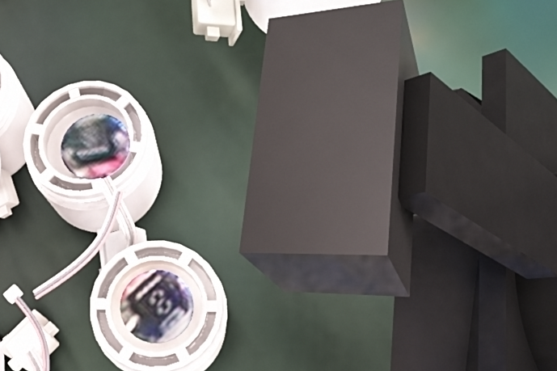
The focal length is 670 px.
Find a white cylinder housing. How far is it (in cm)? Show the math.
Position in the image: (178, 304)
Edges: (90, 313), (227, 313)
Size in the image = 227 - 90 = 137 px
Physical size ≈ 5.2 cm
Distance from the camera = focal length * physical size / size in the image = 670 * 5.2 / 137 = 25.4 cm
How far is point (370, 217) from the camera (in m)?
0.10
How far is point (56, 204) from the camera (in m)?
0.28
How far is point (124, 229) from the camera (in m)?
0.27
